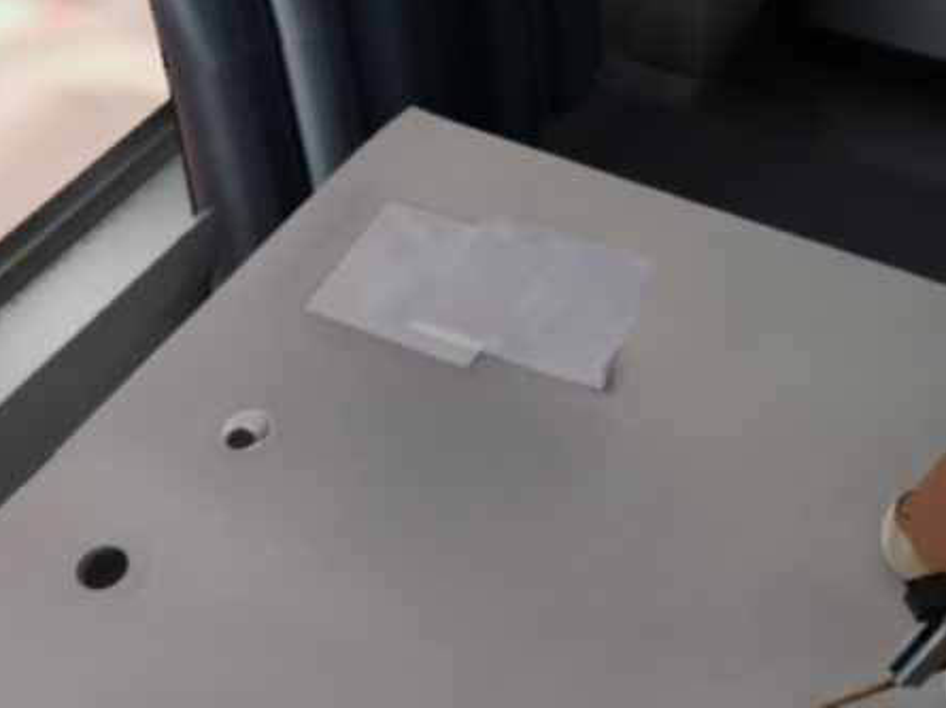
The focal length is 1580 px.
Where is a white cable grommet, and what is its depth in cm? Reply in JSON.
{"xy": [243, 434], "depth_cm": 156.0}
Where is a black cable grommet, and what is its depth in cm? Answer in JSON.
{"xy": [98, 568], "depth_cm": 145.5}
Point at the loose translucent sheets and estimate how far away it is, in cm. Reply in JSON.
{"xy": [409, 300], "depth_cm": 167.7}
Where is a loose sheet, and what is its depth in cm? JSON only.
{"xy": [579, 277], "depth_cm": 168.1}
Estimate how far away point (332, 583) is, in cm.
142.1
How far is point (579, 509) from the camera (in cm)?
145.7
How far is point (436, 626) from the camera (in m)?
1.38
